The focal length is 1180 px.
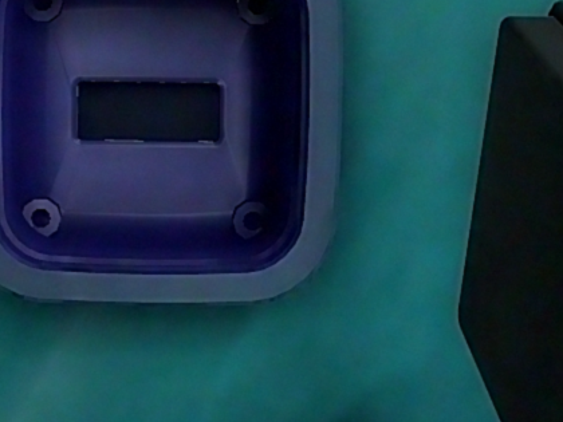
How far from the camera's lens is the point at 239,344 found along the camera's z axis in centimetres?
11.4

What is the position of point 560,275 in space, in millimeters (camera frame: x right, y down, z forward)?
(14, 3, 63)

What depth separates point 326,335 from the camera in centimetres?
11.5

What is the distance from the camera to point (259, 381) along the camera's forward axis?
11.4 cm

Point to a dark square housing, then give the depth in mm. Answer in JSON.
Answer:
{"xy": [196, 173], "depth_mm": 107}

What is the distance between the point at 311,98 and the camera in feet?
0.314

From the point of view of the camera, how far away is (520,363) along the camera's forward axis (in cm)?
7.0

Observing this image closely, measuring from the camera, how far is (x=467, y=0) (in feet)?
0.370

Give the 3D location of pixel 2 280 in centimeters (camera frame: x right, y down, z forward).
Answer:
(-2.3, 0.6, 9.4)

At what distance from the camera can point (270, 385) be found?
11.5 cm

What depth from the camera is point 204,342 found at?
0.113 metres
